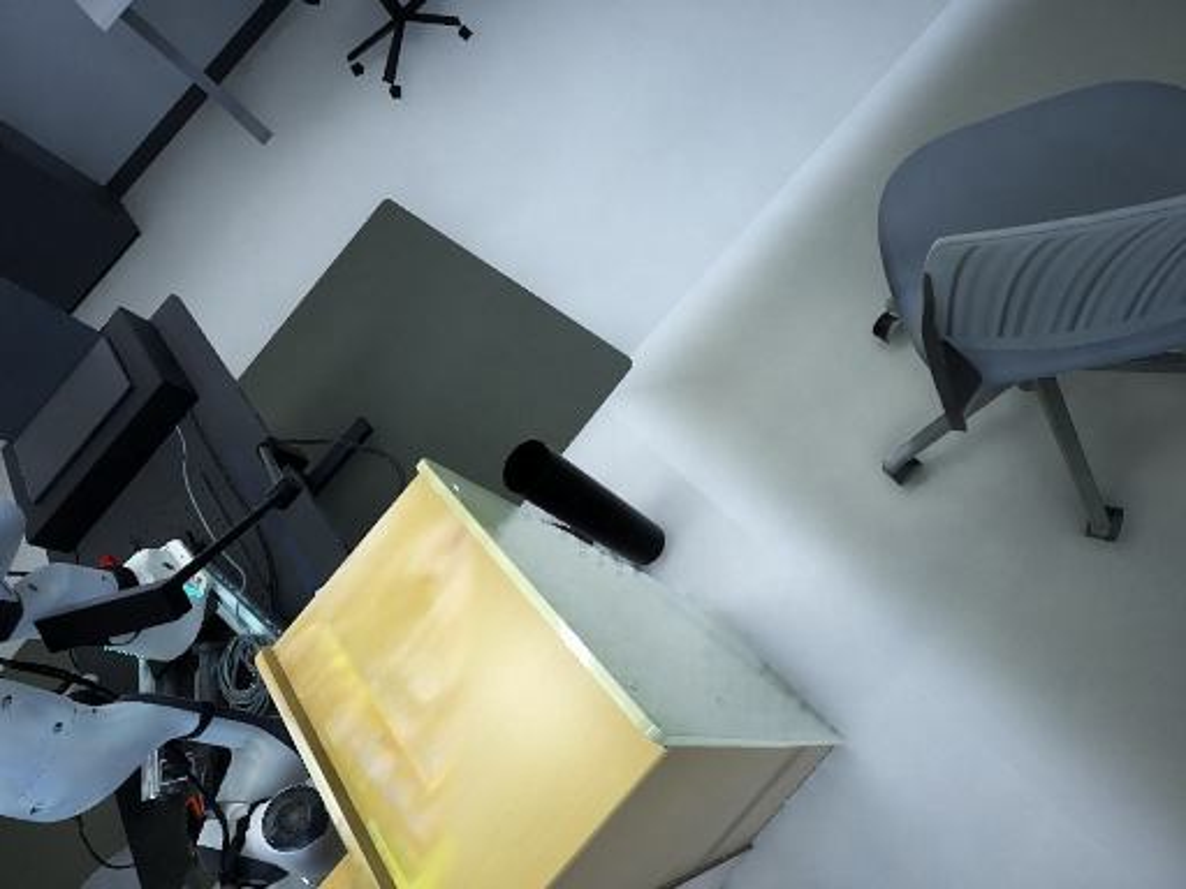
The camera sees the black tube at a depth of 1.61 m.
Edge to edge, the black tube spans 0.11 m.
The z-distance from the camera to the coiled grey cable is 1.12 m.
The chair at (994, 225) sits 1.06 m from the camera.
